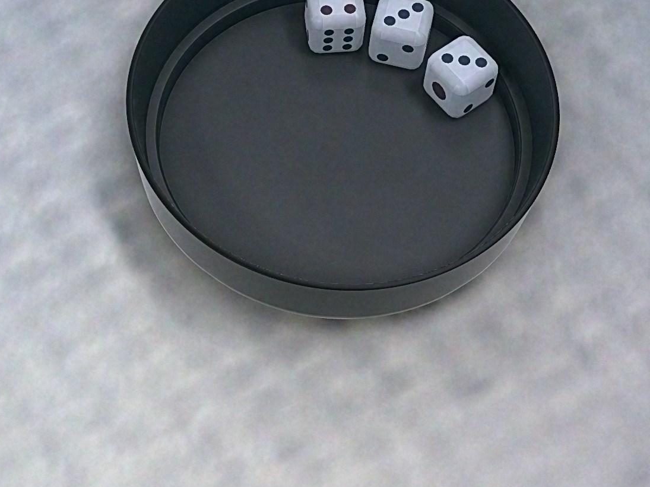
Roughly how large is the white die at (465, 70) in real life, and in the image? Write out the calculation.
Physical size ~ 1.4 cm
Opposite edges: (435, 100), (485, 52)
Apparent size = sqrt((485 - 435)**2 + (100 - 52)**2) = 69 px
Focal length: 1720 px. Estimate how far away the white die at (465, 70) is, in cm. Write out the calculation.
Distance = focal length * physical size / apparent size = 1720 * 1.4 / 69 = 34.9 cm
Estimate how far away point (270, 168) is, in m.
0.336
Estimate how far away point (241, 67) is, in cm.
34.7
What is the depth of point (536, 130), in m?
0.335
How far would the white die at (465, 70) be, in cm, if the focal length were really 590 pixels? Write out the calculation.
Distance = focal length * physical size / apparent size = 590 * 1.4 / 69 = 12.0 cm
